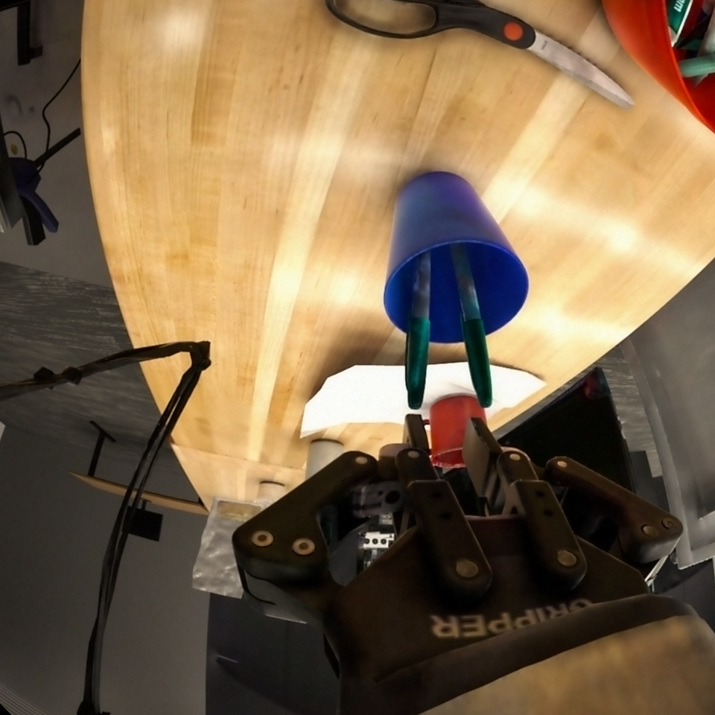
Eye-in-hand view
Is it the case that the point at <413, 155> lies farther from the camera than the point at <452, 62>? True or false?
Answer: True.
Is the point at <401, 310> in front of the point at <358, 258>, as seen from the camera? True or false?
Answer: True.
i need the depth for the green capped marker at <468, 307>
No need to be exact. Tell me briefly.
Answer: About 20 cm.
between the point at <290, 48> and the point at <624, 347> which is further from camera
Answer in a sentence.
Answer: My answer is the point at <624, 347>.
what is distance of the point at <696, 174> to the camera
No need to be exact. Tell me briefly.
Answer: 16 cm or so.
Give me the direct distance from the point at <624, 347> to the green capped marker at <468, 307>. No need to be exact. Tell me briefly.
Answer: Best guess: 124 cm.
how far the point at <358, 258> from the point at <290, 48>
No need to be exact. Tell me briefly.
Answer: Just about 17 cm.
